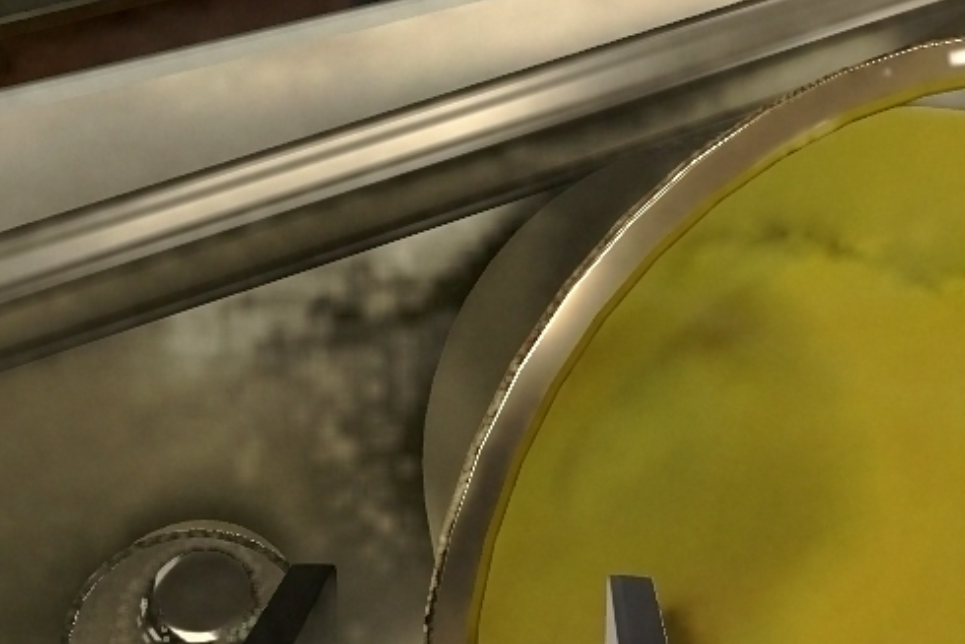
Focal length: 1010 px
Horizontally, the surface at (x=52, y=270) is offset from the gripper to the left.
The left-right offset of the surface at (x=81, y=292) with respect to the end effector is 8.5 cm left.
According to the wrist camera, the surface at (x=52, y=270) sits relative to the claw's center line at 5.0 cm up.
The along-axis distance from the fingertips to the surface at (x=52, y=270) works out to 4.5 cm.
